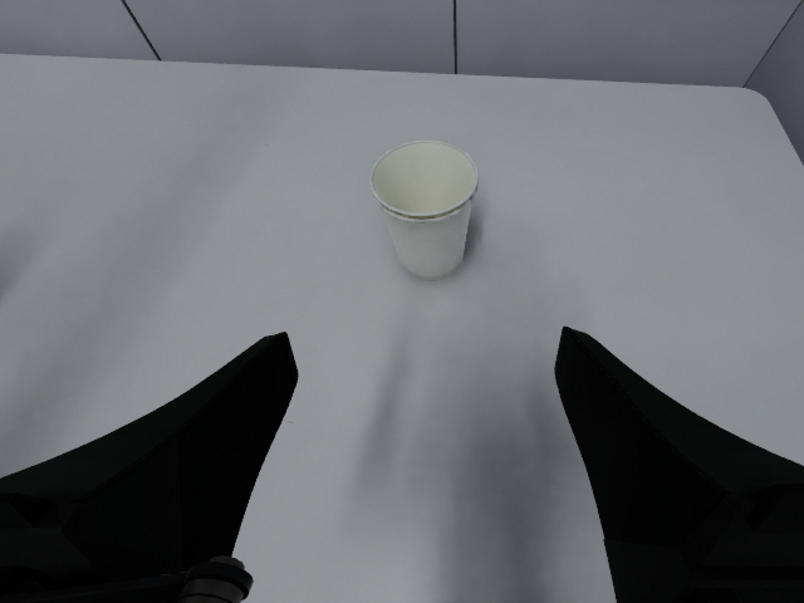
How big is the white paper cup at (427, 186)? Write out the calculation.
Actual size ≈ 9.9 cm
Opposite edges: (408, 141), (459, 264)
Size in pixels = sqrt((459 - 408)^2 + (264 - 141)^2) = 133 px
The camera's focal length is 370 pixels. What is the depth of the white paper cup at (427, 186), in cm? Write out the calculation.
Depth = focal length * actual size / size in pixels = 370 * 9.9 / 133 = 27.5 cm
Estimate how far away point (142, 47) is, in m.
0.504
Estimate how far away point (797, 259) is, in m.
0.313
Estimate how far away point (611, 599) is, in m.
0.201
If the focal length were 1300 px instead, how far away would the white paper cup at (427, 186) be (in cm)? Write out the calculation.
Depth = focal length * actual size / size in pixels = 1300 * 9.9 / 133 = 96.8 cm
